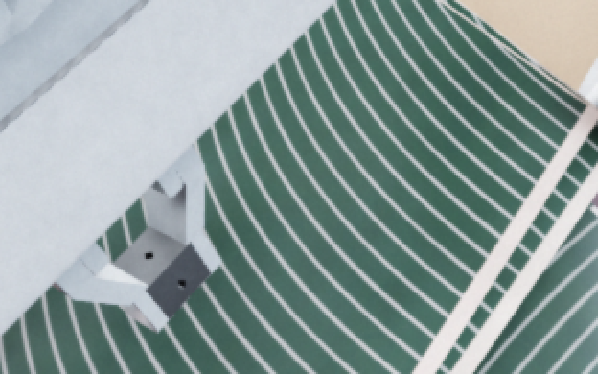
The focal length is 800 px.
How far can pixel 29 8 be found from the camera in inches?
6.24

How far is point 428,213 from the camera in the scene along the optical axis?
32.2cm

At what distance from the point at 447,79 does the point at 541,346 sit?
0.12 m

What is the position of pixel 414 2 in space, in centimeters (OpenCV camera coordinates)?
(5.2, -8.1, 36.2)

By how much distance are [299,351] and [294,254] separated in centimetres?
3.8

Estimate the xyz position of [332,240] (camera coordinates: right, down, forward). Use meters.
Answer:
(0.013, 0.021, 0.312)

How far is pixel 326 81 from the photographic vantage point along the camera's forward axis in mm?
340

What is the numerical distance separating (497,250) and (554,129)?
6.5cm

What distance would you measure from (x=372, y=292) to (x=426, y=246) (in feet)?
0.10

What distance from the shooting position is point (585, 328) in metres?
0.32

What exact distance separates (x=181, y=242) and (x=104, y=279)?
0.092 ft

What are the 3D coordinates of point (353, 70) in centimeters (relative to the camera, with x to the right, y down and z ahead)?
(2.3, -4.9, 34.4)

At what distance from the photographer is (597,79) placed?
456mm

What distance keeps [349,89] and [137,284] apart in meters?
0.15

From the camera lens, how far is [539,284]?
32.4cm

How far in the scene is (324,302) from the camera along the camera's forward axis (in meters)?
0.30

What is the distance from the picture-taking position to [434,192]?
12.82 inches

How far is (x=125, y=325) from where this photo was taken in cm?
28.9
